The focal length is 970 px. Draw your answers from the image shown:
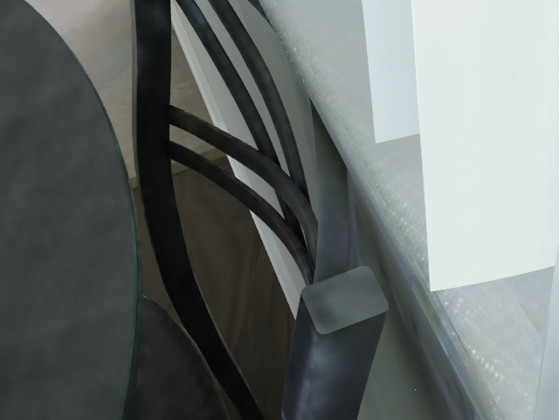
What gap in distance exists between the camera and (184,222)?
5.236 ft

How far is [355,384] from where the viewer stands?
1.439ft

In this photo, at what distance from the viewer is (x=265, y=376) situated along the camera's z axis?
1.39 meters

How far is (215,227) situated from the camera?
5.186 feet

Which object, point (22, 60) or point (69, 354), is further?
point (22, 60)

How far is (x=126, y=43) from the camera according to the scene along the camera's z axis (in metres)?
1.91

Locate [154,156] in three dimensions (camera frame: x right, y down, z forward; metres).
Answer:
(-0.114, -0.049, 0.879)

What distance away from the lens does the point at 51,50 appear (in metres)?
0.76

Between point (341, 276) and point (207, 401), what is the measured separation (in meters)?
0.49

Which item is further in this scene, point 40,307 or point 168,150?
point 168,150

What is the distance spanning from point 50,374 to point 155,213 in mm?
370

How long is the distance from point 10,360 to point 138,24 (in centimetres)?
31.2

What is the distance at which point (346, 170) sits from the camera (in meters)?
0.48

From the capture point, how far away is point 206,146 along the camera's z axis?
1697 mm

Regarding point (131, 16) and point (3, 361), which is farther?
point (131, 16)

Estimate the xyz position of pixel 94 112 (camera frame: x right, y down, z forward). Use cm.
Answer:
(-13.6, -7.2, 70.9)

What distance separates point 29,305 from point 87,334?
0.158 feet
